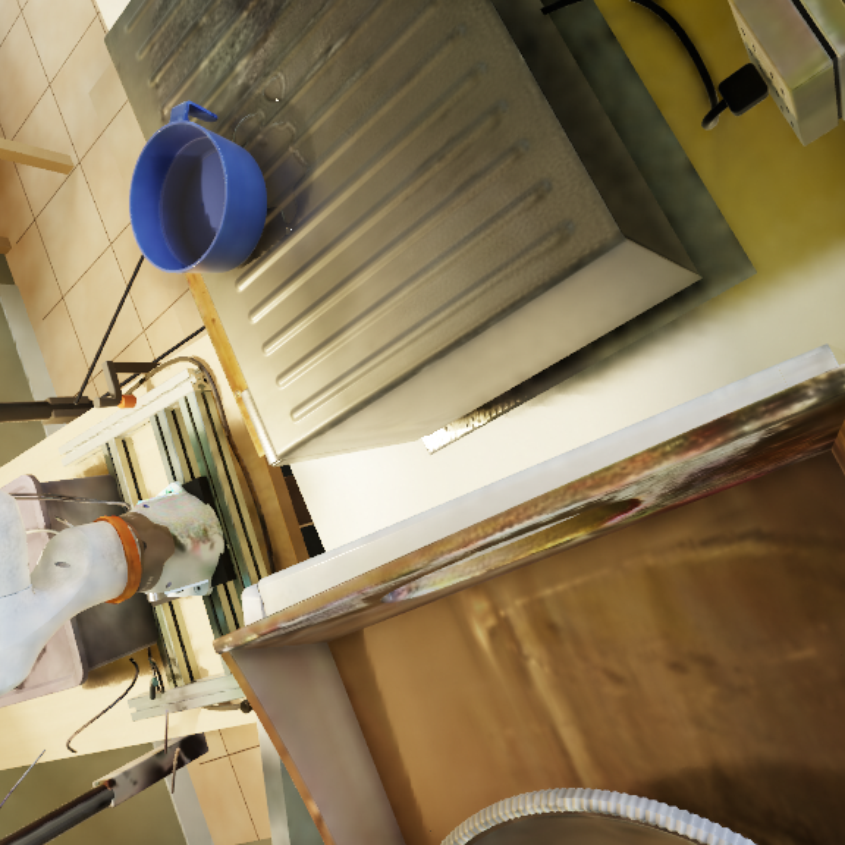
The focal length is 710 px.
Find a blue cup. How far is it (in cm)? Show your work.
Position in the image: (189, 176)
Endpoints: (198, 104), (198, 272)
Size in pixels = 272 - 104 = 168 px
Physical size ≈ 12.9 cm
Depth = focal length × physical size / size in pixels = 710 × 12.9 / 168 = 54.5 cm
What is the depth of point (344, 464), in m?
0.828
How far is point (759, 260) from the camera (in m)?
0.573
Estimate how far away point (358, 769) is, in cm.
43.0
